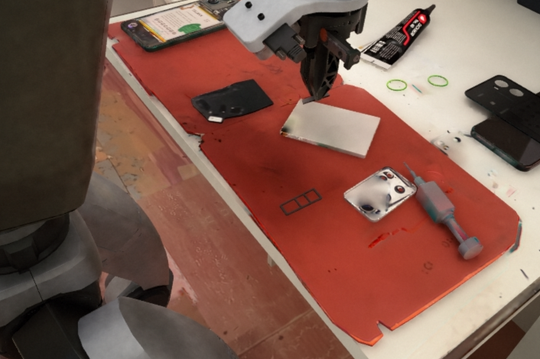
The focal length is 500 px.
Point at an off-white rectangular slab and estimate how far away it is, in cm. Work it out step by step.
Pixel: (325, 130)
Opposite edges: (289, 114), (372, 138)
Span in the image = √((372 − 289)² + (138 − 114)²) = 86 px
True span ≈ 8.8 cm
Distance from the camera = focal length × true span ÷ span in the image = 500 × 8.8 ÷ 86 = 51.2 cm
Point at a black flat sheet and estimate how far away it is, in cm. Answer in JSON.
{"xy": [229, 105], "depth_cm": 52.3}
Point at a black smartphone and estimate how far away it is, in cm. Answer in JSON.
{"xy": [509, 150], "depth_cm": 50.0}
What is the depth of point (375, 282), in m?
0.381
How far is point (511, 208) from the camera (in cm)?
44.9
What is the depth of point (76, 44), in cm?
27.6
